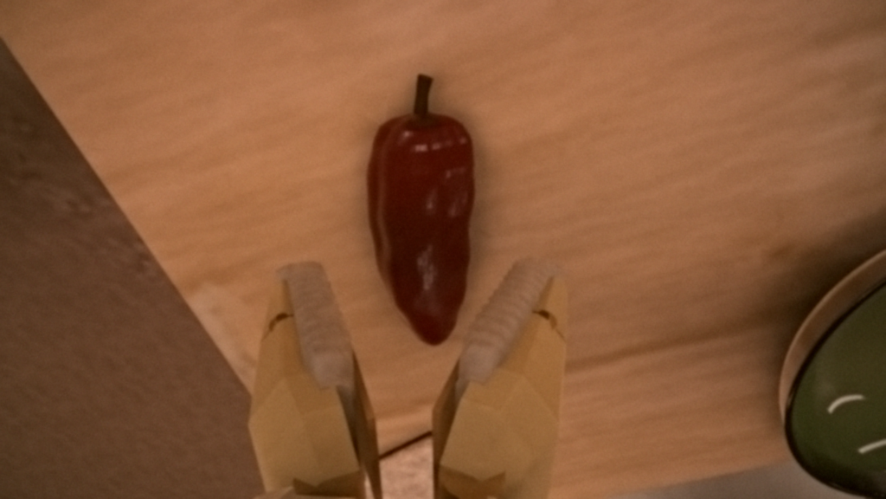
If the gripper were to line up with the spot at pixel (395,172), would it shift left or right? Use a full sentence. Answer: Aligning the TCP with the spot at pixel (395,172) requires a shift to the left.
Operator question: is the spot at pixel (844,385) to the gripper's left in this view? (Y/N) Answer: N
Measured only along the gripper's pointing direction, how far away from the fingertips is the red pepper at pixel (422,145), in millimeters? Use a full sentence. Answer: The forward distance from the fingertips along the gripper's axis to the red pepper at pixel (422,145) is 38 mm.
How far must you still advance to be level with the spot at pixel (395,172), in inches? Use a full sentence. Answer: Along the tool axis, the spot at pixel (395,172) sits beyond the tool tip by 1.6 in.
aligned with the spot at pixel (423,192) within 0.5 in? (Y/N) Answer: N
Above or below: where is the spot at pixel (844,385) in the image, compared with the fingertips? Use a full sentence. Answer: In the image, the spot at pixel (844,385) is below the fingertips.
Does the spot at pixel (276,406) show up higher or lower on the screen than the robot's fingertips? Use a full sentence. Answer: In the photo, the spot at pixel (276,406) appears lower than the robot's fingertips.
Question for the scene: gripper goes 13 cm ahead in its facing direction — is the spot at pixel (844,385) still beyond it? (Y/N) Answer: N
